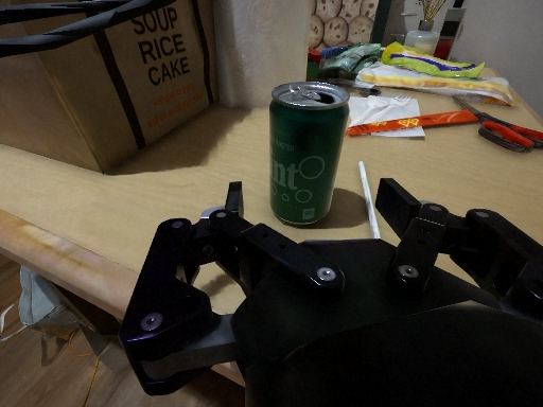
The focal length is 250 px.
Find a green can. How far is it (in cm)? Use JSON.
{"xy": [303, 151], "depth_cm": 17.4}
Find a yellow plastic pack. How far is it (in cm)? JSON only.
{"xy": [401, 54], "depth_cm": 56.3}
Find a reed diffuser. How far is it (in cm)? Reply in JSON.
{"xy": [425, 40], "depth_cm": 60.7}
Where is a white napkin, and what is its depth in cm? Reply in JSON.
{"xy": [353, 106], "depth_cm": 44.9}
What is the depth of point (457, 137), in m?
0.363
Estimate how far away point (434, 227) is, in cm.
9.9
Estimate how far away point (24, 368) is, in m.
0.804
